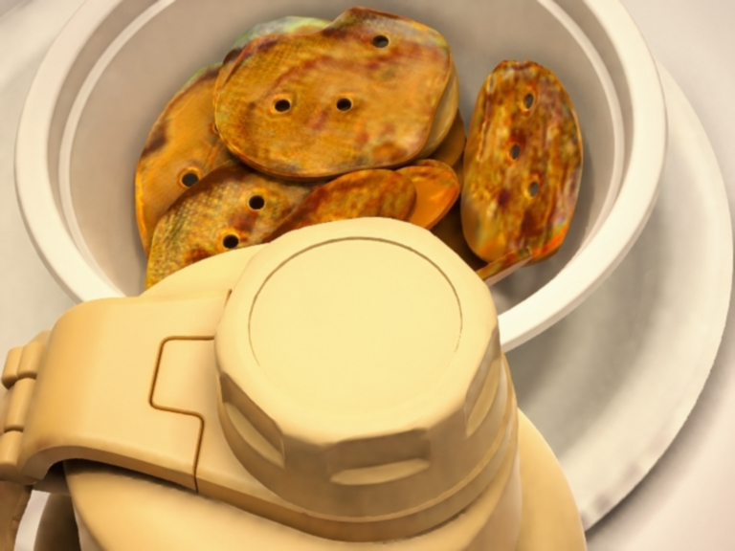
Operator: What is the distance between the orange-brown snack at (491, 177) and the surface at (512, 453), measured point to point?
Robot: 29.8 cm
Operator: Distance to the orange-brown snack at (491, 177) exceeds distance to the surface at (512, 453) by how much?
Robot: 29.4 cm
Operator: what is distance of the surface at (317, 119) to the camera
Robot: 72.0 cm
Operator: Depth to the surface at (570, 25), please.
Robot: 71.2 cm
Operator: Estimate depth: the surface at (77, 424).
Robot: 42.2 cm
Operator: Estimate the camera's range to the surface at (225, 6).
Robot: 73.5 cm
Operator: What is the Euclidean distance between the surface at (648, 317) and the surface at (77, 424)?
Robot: 30.9 cm
